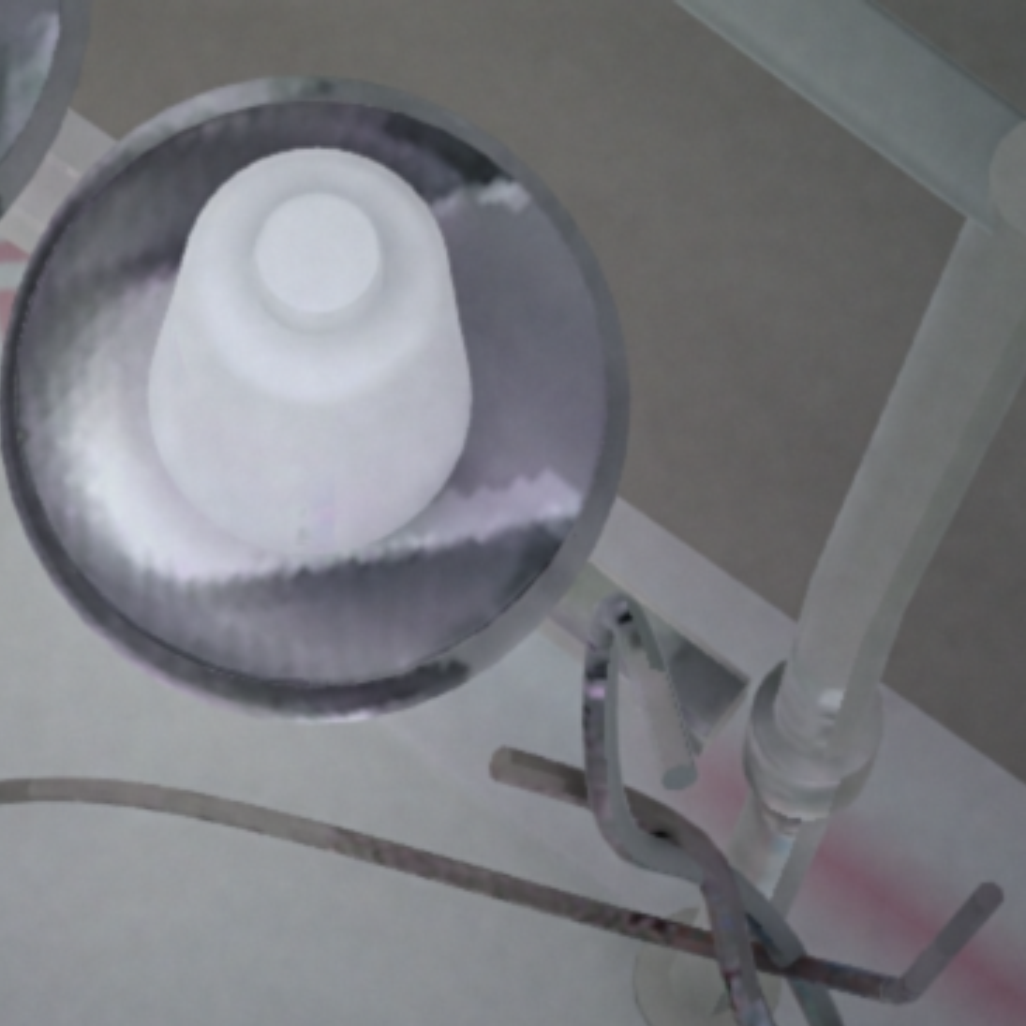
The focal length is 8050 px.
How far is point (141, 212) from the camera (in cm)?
143.3
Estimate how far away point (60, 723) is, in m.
1.729
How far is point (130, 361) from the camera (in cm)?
143.0
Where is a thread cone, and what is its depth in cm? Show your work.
Position in the image: (262, 327)
Edges: (154, 351), (463, 351)
Apparent size = 463 - 154 = 309 px
True size ≈ 5.6 cm
Distance from the camera = focal length · true size / apparent size = 8050 · 5.6 / 309 = 145.9 cm
